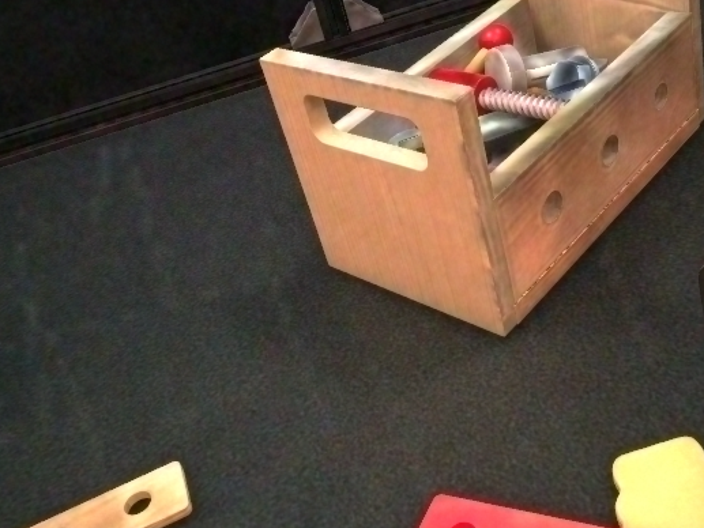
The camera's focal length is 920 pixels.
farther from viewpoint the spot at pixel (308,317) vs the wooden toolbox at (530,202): the spot at pixel (308,317)
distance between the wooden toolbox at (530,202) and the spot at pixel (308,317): 13.6 cm
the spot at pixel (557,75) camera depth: 46.8 cm
